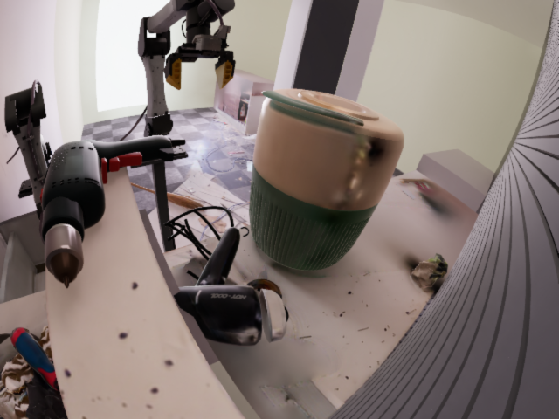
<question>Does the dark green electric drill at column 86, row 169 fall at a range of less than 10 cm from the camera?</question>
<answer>No</answer>
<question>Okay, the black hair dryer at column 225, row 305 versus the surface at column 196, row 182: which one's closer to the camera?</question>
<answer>black hair dryer at column 225, row 305</answer>
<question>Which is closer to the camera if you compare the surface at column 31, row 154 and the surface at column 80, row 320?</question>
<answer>surface at column 80, row 320</answer>
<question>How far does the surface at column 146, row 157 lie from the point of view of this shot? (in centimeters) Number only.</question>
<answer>32.3</answer>
